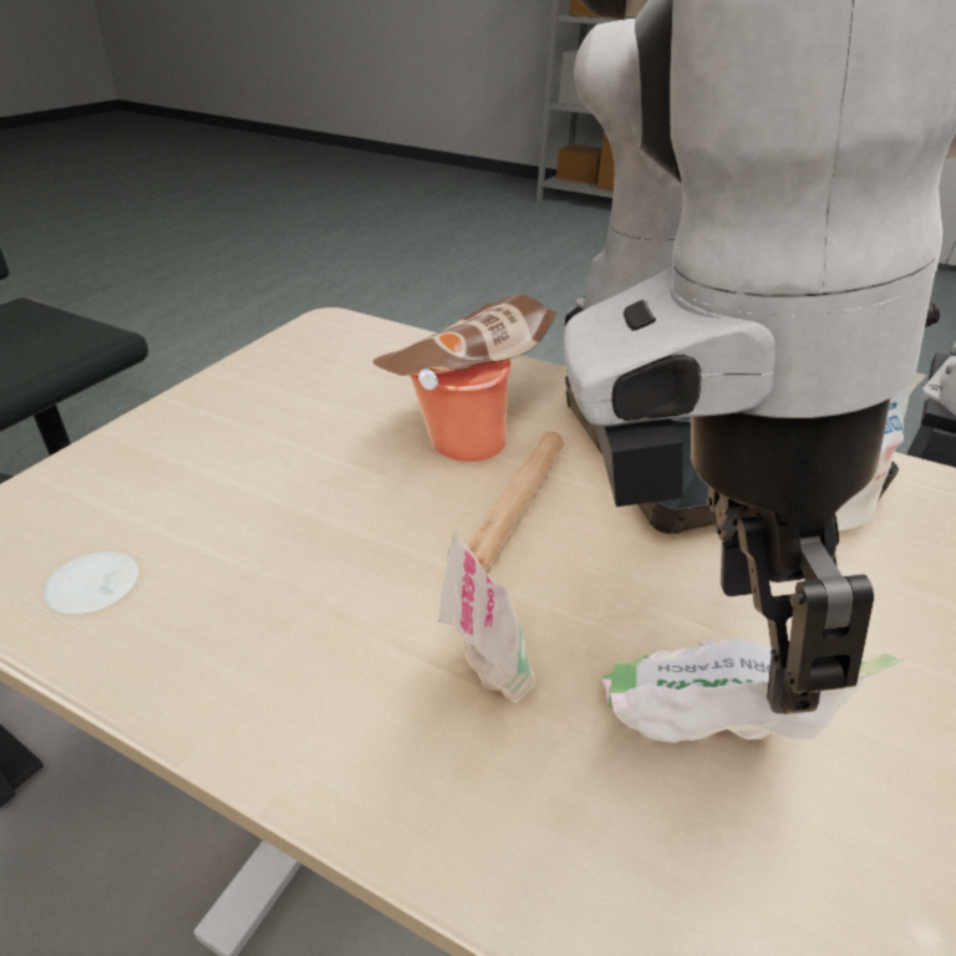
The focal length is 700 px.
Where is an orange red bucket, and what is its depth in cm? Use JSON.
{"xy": [464, 418], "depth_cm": 73.5}
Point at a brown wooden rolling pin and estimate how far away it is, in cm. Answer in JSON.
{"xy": [488, 538], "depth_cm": 64.0}
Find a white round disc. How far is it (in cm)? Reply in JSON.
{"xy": [101, 576], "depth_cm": 61.8}
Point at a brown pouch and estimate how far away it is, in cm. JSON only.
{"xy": [483, 342], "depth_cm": 73.1}
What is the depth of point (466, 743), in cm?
50.3
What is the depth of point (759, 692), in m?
0.373
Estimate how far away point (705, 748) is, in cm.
50.7
